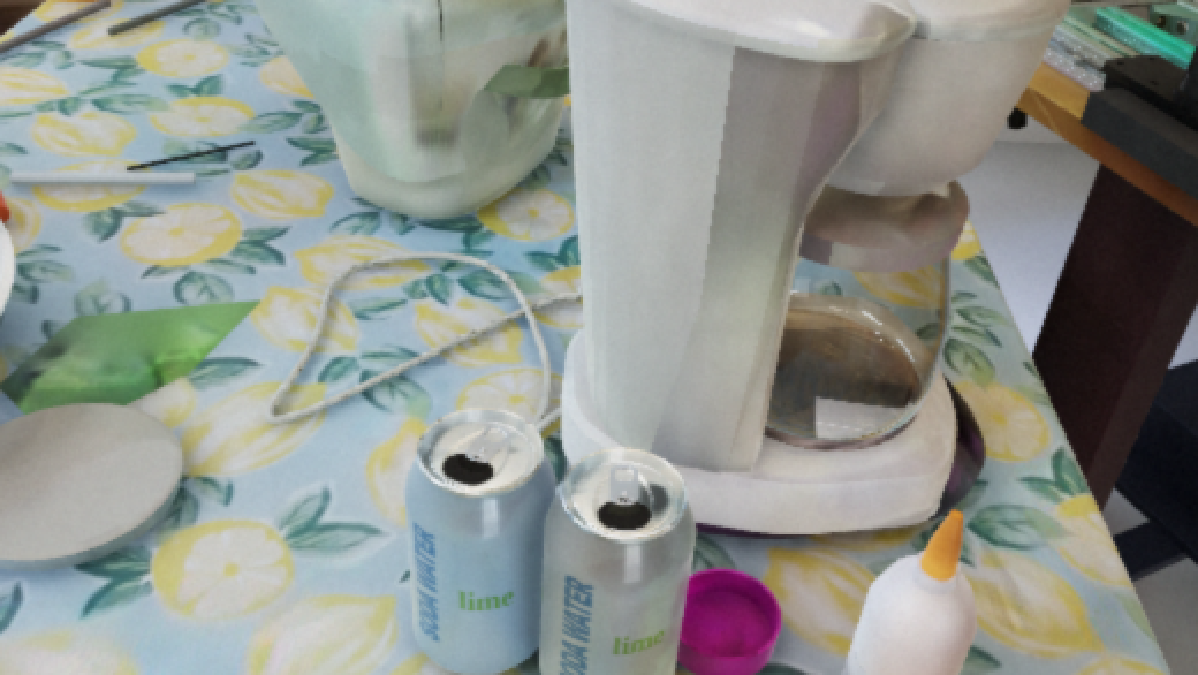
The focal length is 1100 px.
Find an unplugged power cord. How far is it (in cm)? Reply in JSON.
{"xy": [549, 420], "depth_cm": 64.7}
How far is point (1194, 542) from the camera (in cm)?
141.3
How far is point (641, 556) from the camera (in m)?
0.45
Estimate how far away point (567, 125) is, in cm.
98.5
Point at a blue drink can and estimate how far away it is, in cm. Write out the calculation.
Position in the image: (459, 616)
Edges: (479, 407), (479, 674)
Apparent size = 674 - 407 = 267 px
Physical size ≈ 12.7 cm
Distance = focal length · physical size / apparent size = 1100 · 12.7 / 267 = 52.3 cm
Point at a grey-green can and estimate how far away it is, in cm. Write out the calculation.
Position in the image: (630, 547)
Edges: (541, 580), (688, 586)
Apparent size = √((688 - 541)² + (586 - 580)²) = 147 px
Physical size ≈ 6.4 cm
Distance = focal length · physical size / apparent size = 1100 · 6.4 / 147 = 47.9 cm
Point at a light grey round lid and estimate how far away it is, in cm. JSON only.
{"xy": [58, 466], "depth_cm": 57.8}
